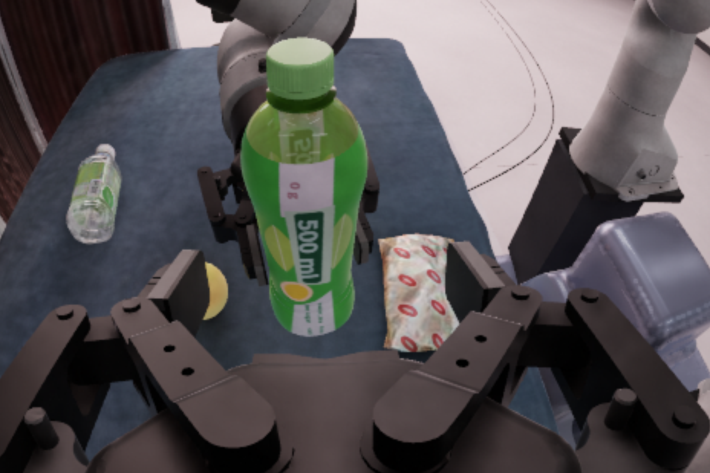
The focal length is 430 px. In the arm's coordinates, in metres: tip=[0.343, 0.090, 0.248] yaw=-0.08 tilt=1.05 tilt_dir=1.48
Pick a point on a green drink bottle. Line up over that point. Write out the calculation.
Green drink bottle: at (311, 262)
Going straight down, the gripper lands at: (330, 436)
Gap right in the picture ≈ -0.008 m
Gap up in the picture ≈ 0.051 m
Picture right, in the arm's axes = (cos(yaw), sin(yaw)) = (cos(-0.08), sin(-0.08)) = (0.997, -0.080)
Picture up, in the arm's axes = (-sin(yaw), cos(yaw)) = (0.080, 0.997)
Move = gap right × picture right + gap up × picture up = -0.008 × (0.997, -0.080) + 0.051 × (0.080, 0.997) = (-0.004, 0.051) m
New position = tip + move = (0.343, 0.090) + (-0.004, 0.051) = (0.339, 0.141) m
Distance to move = √((-0.004)² + 0.051²) = 0.051 m
Lined up before the move (within 0.02 m)? 0.051 ≥ 0.02, so no
